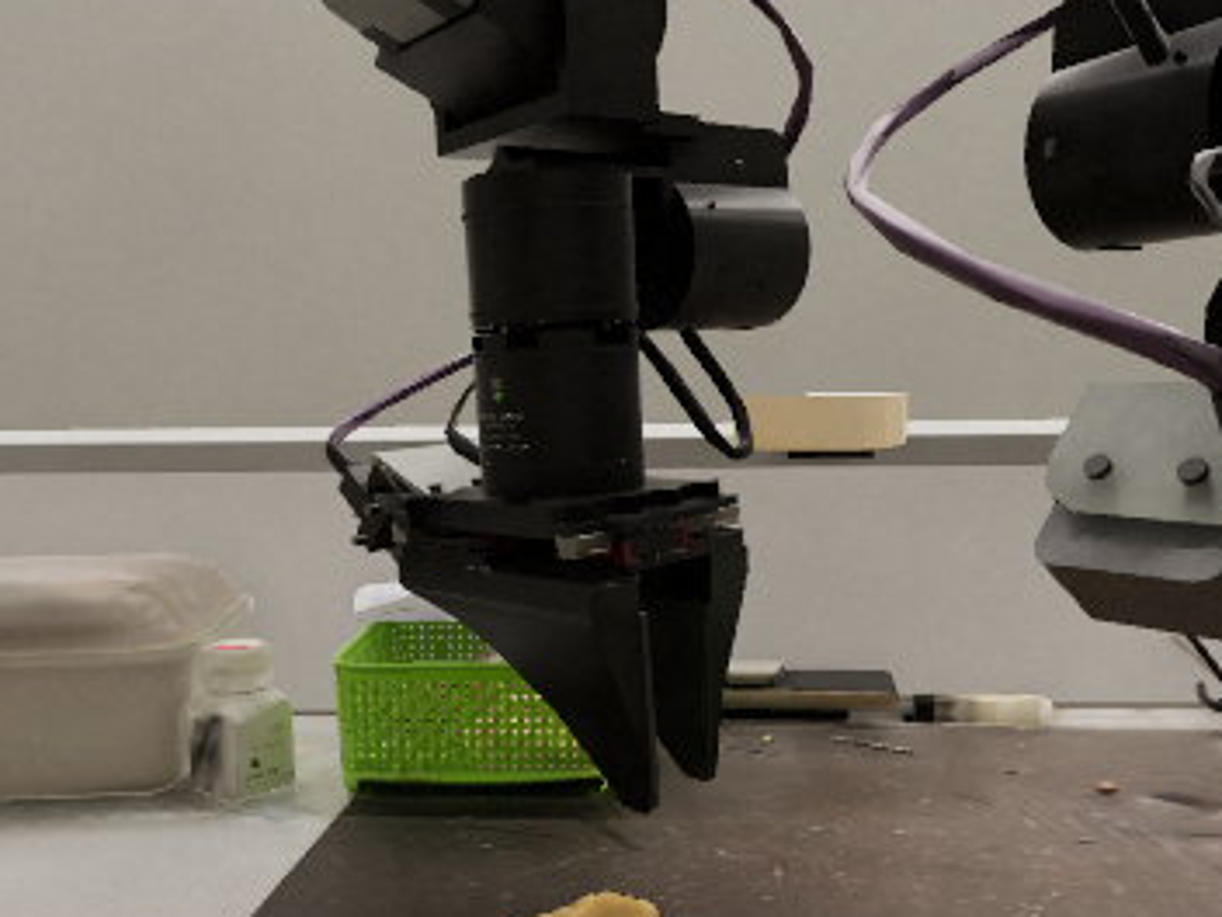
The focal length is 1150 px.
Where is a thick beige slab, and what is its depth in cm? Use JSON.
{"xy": [824, 428], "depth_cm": 50.9}
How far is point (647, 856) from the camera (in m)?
0.456
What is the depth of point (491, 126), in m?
0.375
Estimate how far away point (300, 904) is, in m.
0.417
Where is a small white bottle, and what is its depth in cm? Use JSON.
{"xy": [227, 734], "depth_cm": 51.8}
